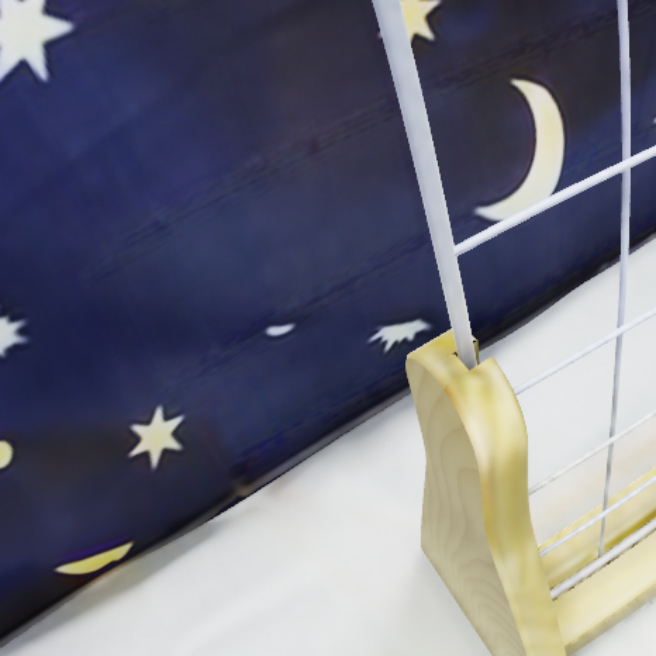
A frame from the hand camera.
Would you say the spot at <446, 218> or the spot at <504, 541> is farther from the camera? Return JSON. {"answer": "spot at <504, 541>"}
What's the camera's distance to the spot at <590, 611> in millimeters? Return JSON. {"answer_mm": 261}
Of the two, the spot at <448, 524> and the spot at <645, 563>, which is closest to the camera? Return JSON. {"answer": "spot at <448, 524>"}
Distance of the spot at <446, 218> relative to the spot at <504, 541> in millimeters? Return JSON. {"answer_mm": 89}
